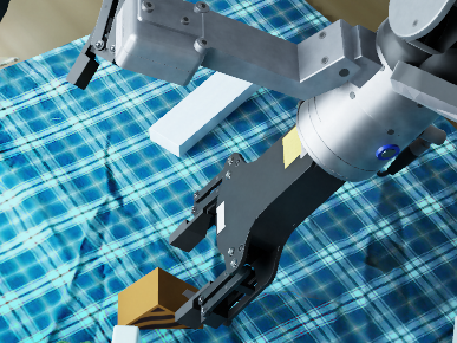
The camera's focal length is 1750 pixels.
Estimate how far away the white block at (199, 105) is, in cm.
123.8
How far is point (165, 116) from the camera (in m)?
1.212
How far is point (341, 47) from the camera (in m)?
0.930
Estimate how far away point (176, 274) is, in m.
1.124
